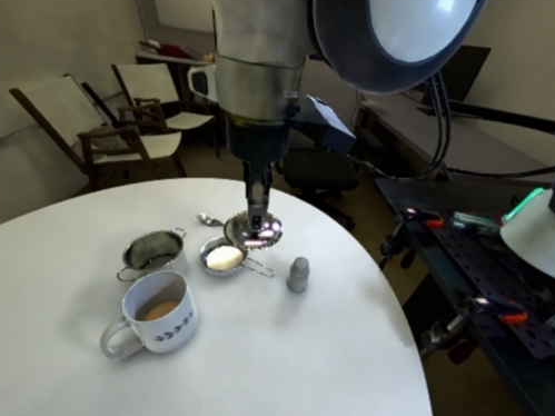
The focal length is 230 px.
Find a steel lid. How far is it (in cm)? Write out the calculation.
Location: (233, 229)
Endpoints: (223, 230), (282, 230)
Size in the image = 282 - 223 = 59 px
Real size ≈ 9.2 cm
Depth = focal length × real size / size in the image = 230 × 9.2 / 59 = 35.9 cm
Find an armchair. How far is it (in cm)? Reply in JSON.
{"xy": [199, 122], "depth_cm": 198.1}
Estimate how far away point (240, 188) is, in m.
0.717
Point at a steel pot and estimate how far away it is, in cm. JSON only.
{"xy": [152, 255], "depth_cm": 47.2}
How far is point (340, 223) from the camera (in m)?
1.783
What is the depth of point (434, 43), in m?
0.129
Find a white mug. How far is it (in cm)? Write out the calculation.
Location: (166, 290)
Endpoints: (133, 283), (154, 351)
Size in the image = √((154 - 133)² + (351 - 283)²) = 71 px
Real size ≈ 10.7 cm
Depth = focal length × real size / size in the image = 230 × 10.7 / 71 = 34.7 cm
